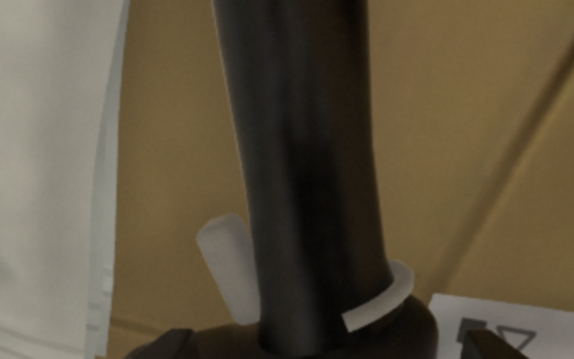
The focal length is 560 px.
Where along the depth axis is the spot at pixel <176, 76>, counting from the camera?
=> 0.150 meters.
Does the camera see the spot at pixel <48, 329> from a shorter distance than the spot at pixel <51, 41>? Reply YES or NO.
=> NO.
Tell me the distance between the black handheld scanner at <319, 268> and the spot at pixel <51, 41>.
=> 0.069 meters.
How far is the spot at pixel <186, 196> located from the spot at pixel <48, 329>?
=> 0.050 meters.
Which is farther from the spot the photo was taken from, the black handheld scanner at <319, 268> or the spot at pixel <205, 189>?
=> The spot at pixel <205, 189>.
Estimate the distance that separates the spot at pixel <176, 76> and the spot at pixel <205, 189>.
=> 0.032 meters.
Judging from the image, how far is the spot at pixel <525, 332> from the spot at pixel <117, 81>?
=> 0.135 meters.
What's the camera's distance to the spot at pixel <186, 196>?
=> 0.165 meters.
